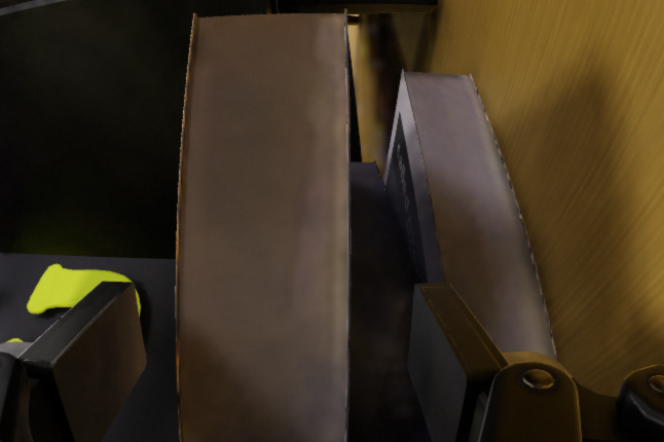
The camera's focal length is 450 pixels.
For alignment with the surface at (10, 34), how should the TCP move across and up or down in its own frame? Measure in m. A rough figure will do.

Move 0.21 metres to the left and 0.12 metres up.

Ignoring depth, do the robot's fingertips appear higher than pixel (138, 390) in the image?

Yes.

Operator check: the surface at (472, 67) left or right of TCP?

From what I can see, right.

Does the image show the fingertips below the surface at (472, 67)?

Yes.

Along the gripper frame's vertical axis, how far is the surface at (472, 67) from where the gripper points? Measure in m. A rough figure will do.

The up/down move of the end effector in its own frame that lines it up with the surface at (472, 67) is 0.07 metres up.

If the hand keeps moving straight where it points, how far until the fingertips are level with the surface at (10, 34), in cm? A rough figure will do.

20 centimetres forward.

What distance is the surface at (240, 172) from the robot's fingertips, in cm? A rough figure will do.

Close to 3 centimetres.

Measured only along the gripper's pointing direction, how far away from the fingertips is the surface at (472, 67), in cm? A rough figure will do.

Around 13 centimetres to go.

